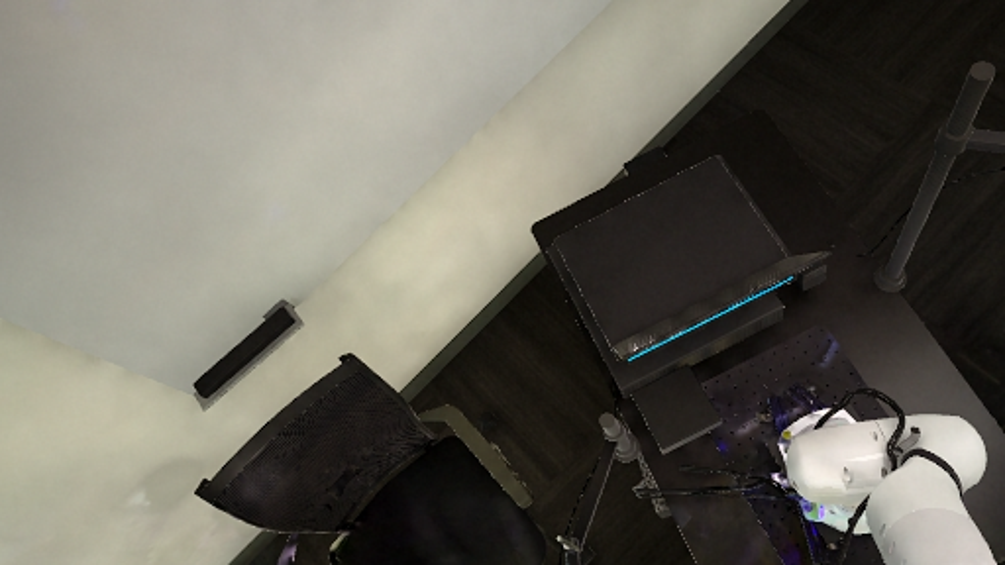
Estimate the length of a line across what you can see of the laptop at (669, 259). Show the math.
True size ≈ 37.1 cm
Edges: (587, 303), (757, 214)
Size in pixels = √((757 − 587)² + (303 − 214)²) = 192 px
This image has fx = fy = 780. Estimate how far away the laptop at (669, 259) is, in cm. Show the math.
Depth = focal length × true size / size in pixels = 780 × 37.1 / 192 = 150.7 cm
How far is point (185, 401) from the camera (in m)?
1.826
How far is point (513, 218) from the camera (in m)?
2.341
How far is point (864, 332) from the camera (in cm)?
153.6
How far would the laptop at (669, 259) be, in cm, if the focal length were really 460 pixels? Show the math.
Depth = focal length × true size / size in pixels = 460 × 37.1 / 192 = 88.9 cm
